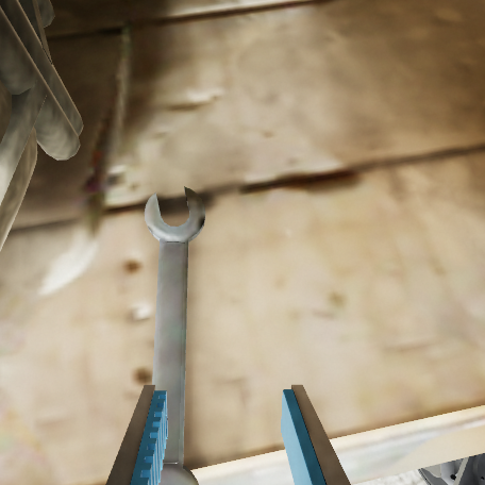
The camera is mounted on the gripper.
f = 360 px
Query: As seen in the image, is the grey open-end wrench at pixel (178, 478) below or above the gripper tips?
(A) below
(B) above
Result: (A) below
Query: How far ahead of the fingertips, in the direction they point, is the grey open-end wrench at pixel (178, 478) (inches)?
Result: 0.2 in
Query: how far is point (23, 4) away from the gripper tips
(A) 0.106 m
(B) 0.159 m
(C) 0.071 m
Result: (B) 0.159 m
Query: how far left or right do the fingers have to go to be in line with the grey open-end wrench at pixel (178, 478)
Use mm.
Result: left: 16 mm
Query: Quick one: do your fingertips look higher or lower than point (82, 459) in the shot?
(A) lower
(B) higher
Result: (B) higher
